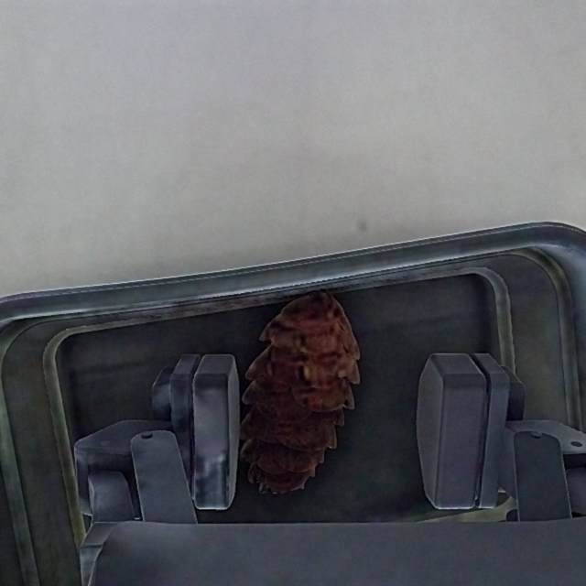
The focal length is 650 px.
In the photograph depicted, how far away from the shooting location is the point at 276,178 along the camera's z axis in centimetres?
21.3

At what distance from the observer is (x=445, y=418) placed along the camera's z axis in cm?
15.7

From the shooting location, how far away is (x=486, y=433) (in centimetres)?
15.8

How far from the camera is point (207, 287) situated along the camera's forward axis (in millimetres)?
151

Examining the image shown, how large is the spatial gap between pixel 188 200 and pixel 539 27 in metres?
0.131

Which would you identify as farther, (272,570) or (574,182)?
(574,182)

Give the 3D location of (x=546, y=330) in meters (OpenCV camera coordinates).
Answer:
(0.074, 0.011, 0.190)

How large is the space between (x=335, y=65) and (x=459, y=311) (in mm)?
92

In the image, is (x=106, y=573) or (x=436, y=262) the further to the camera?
(x=436, y=262)

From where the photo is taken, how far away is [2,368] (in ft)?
0.558

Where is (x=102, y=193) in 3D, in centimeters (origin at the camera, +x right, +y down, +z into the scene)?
(-6.1, -3.2, 20.8)

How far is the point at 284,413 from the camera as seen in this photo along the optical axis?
0.187 meters

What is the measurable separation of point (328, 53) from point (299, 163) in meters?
0.037

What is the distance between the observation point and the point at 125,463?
0.469 feet

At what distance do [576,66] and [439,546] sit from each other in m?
0.182

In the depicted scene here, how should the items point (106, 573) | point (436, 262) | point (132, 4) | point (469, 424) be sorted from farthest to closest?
1. point (132, 4)
2. point (436, 262)
3. point (469, 424)
4. point (106, 573)

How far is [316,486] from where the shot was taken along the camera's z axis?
22.2 cm
